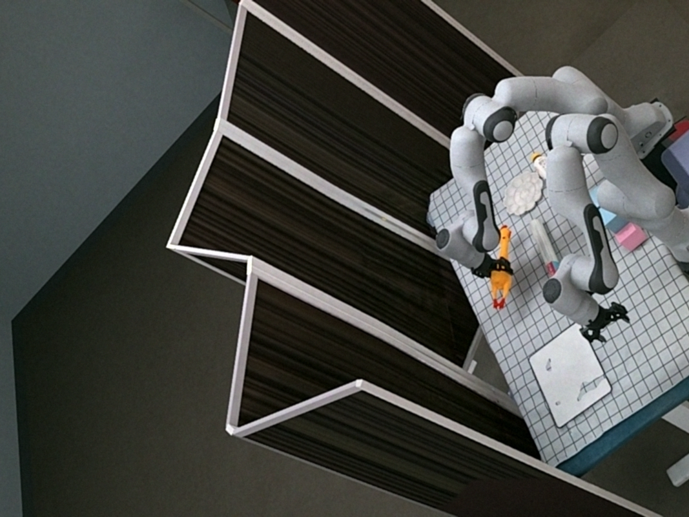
Q1. depth from camera for the rubber chicken at 501,278
Give it in m. Tell me briefly.
A1. Somewhere near 3.92 metres.

Q2. Estimate how far from the lens the table at 662,401 is. Give it in m. Tell me briefly.
A2. I'd say 3.38 metres.

Q3. Where along the depth axis is the white board at 566,358, counting from the camera (m)? Tell me briefly.
A3. Looks like 3.70 metres.

Q4. What's the depth of the white paint palette at 527,192 in this frame (m)? Tell me briefly.
A4. 4.12 metres from the camera.

Q5. I'd like the distance from the camera to the plastic food wrap roll at 539,238. Give it in m. Tell me briefly.
A5. Looks like 3.93 metres.

Q6. How far away from the viewer does the pink cube at 627,234 sit (m)? Tell me briefly.
A6. Approximately 3.63 metres.

Q7. Depth estimate for point 519,300, please. Give it in m. Tell me briefly.
A7. It's about 3.95 metres away.

Q8. Which is nearer to us in this shot, point 589,200 or point 308,145? Tell me briefly.
A8. Should be point 589,200.

